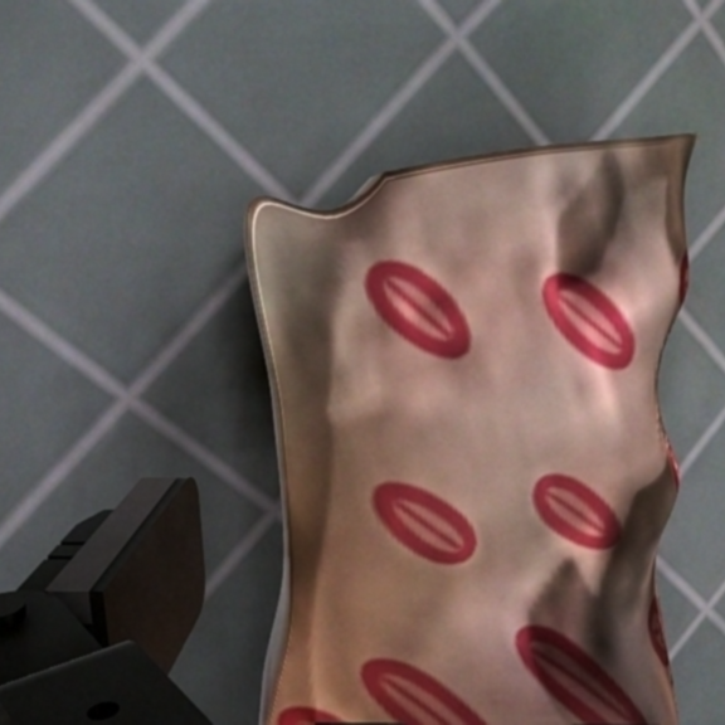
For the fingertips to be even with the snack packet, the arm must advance 2.6 cm.
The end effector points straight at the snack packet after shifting 0.5 cm to the left and 1.1 cm up.
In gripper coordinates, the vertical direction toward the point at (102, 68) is up.
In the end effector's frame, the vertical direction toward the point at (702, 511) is down.
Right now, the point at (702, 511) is 12.1 cm from the gripper tips.
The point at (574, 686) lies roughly 6.1 cm from the fingertips.
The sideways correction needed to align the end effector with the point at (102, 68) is 6.7 cm to the left.
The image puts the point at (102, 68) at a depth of 17.6 cm.
